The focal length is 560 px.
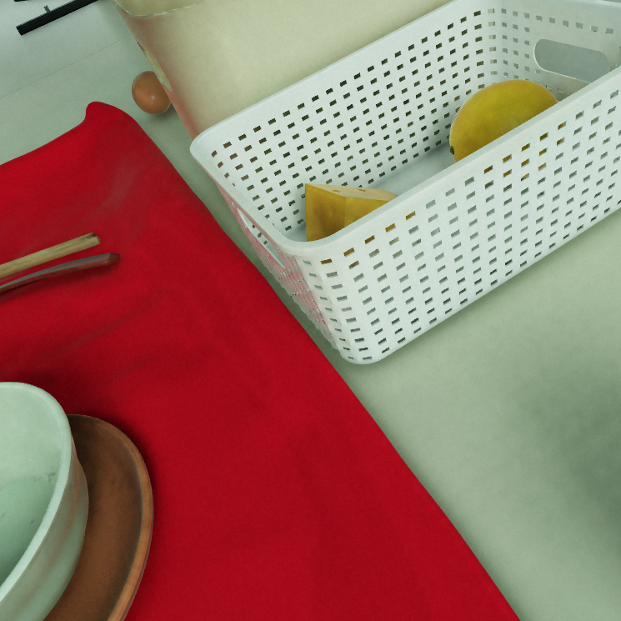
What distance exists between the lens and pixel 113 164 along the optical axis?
504 mm

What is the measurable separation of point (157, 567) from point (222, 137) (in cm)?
22.3

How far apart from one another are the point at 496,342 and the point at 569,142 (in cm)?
9.5

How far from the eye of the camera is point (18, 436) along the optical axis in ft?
0.88

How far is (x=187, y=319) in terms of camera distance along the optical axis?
33.6cm

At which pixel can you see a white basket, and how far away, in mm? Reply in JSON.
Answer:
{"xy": [438, 280], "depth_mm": 260}

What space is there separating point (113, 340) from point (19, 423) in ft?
0.29

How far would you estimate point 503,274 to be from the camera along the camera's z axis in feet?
0.93

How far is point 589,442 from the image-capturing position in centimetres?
22.0

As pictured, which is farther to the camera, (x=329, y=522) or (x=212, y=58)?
(x=212, y=58)

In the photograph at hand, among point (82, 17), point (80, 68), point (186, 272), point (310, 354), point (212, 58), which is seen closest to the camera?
point (310, 354)

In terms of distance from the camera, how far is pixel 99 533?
0.808 feet

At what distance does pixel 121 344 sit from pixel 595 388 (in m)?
0.26

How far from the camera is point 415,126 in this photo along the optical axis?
0.37 metres

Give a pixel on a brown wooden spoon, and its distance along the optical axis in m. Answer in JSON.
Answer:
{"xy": [8, 287], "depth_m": 0.399}

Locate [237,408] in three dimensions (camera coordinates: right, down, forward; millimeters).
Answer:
(-37, 49, 279)

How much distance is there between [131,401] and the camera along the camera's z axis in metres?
0.30

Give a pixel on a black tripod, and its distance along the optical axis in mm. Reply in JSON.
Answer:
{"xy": [42, 21], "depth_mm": 1120}

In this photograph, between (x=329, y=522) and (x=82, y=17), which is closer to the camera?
(x=329, y=522)

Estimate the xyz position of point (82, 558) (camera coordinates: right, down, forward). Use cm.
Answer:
(-9.8, 10.7, 24.0)
